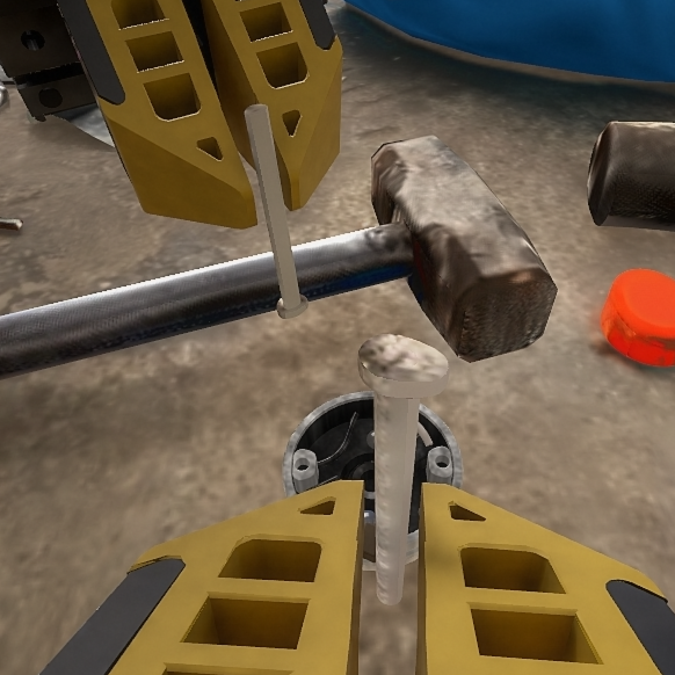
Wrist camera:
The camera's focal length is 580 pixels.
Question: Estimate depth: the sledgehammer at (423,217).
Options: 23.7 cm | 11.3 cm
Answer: 23.7 cm

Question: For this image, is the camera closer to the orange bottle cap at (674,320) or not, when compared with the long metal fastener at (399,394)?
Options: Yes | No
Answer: No

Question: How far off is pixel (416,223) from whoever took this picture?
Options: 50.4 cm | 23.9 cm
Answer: 23.9 cm

